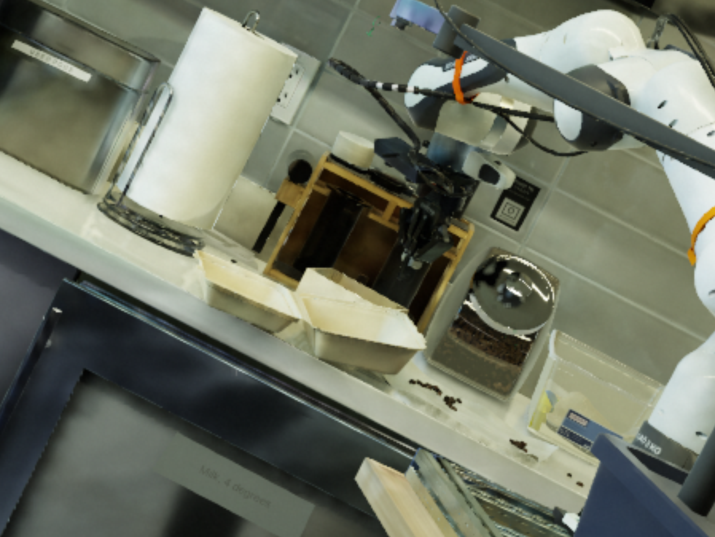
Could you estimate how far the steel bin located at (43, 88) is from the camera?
3.14 m
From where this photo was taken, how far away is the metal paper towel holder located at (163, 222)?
3.08 m
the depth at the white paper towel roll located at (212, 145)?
3.03 m
